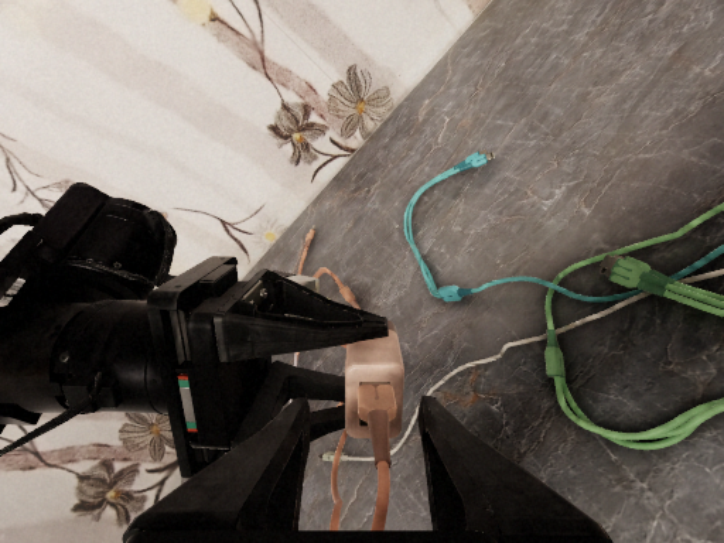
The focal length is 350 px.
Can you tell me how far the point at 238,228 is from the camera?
2.125ft

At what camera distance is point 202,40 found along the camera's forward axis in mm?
451

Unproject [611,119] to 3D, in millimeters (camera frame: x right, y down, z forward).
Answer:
(208, -126, 287)

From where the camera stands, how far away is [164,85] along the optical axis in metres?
0.472

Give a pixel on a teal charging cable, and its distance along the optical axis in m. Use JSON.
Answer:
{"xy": [456, 292], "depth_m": 0.307}

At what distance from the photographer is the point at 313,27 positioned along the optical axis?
471 millimetres

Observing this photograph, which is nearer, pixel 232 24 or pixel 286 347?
pixel 286 347

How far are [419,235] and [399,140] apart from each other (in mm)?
171

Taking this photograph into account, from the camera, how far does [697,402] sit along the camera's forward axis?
194mm

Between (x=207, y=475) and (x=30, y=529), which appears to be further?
(x=30, y=529)

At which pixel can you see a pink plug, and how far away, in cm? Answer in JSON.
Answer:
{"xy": [371, 412], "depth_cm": 13.1}

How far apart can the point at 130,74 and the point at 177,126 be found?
0.257 ft

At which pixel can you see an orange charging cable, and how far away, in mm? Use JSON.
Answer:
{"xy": [379, 514], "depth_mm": 101}

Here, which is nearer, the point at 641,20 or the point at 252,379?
the point at 252,379

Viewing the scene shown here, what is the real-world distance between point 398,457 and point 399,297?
0.153m

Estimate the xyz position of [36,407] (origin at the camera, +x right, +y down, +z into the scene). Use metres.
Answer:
(-0.162, 0.068, 0.171)

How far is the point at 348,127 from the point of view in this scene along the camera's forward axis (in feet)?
1.873

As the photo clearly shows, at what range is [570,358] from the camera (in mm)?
243

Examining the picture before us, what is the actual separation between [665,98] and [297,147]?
1.527 ft

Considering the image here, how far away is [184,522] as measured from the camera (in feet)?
0.221
